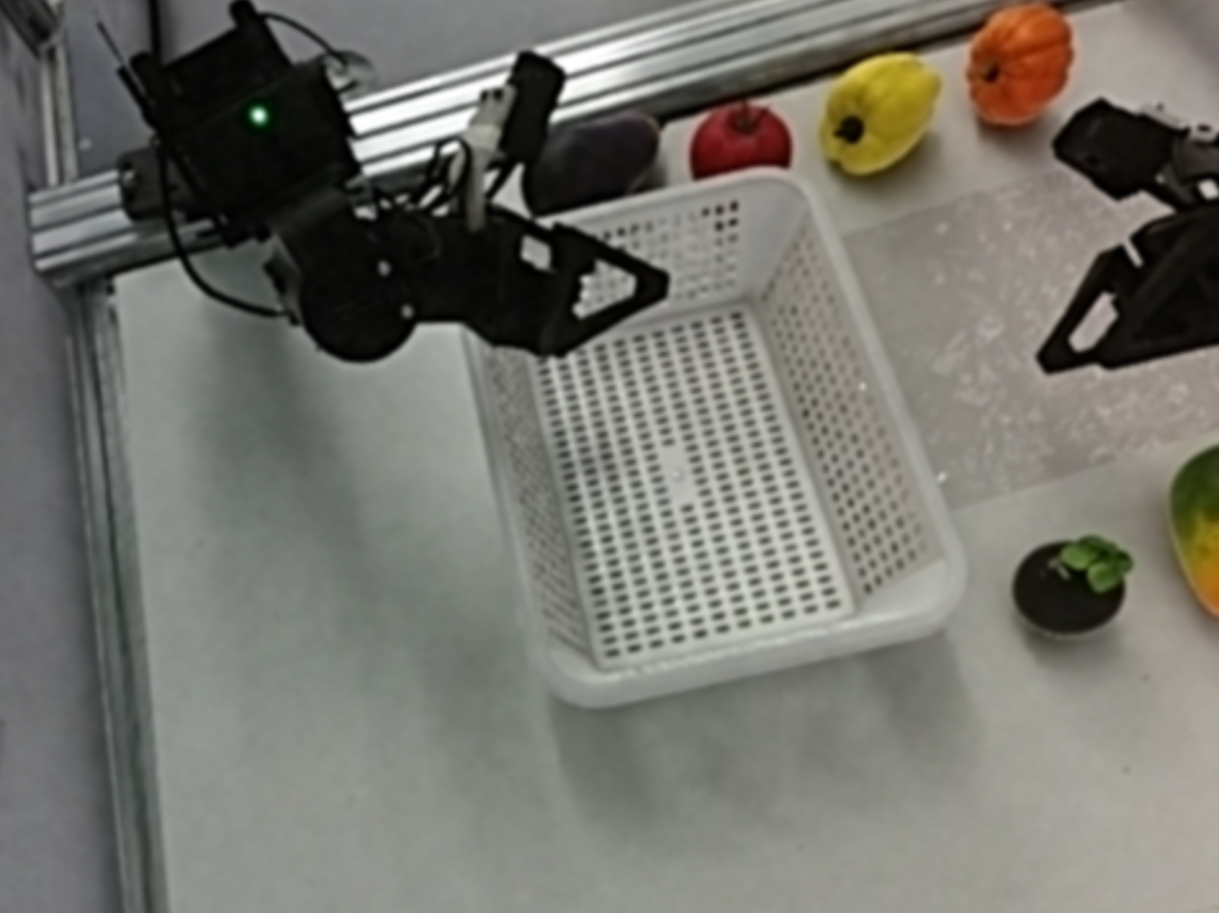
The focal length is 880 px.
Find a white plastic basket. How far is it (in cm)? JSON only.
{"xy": [775, 212], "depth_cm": 63.6}
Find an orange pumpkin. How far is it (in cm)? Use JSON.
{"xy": [1029, 70], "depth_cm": 67.2}
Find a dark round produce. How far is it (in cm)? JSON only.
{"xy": [1078, 582], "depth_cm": 55.0}
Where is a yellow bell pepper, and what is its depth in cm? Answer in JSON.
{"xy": [901, 99], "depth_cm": 66.7}
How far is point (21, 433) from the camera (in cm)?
67.5
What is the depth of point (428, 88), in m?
0.806
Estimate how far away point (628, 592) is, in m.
0.636
